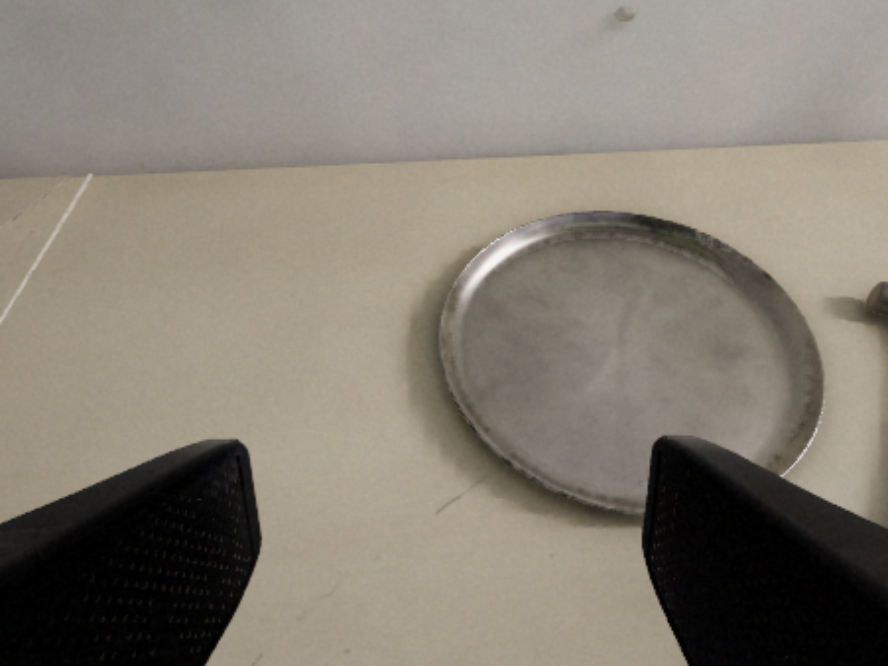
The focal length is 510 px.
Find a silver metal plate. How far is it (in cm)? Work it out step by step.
Pixel: (611, 371)
Edge pixels: (457, 405), (799, 308)
Size in pixels = sqrt((799 - 457)**2 + (405 - 308)**2) = 355 px
Real size ~ 25.9 cm
Depth = focal length * real size / size in pixels = 510 * 25.9 / 355 = 37.2 cm
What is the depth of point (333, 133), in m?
0.479
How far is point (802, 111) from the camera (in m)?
0.490
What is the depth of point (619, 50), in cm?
43.5
